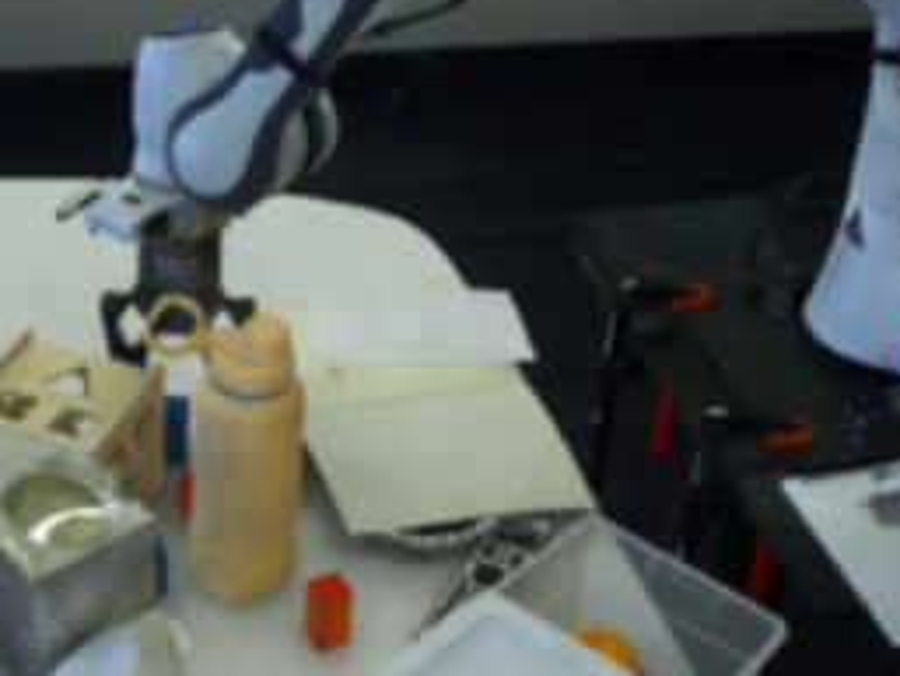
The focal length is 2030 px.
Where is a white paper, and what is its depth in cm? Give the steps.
Location: (421, 320)
Edge pixels: (312, 327), (524, 327)
Span in the image = 524 − 312 = 212 px
True span ≈ 21.5 cm
Depth = focal length × true span / span in the image = 2030 × 21.5 / 212 = 205.9 cm
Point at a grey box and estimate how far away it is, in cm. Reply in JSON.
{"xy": [61, 516], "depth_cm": 153.5}
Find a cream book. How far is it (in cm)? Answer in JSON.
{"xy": [355, 436], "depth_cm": 187.2}
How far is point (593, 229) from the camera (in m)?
2.01
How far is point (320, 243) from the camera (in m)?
2.23
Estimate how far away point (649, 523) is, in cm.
305.5
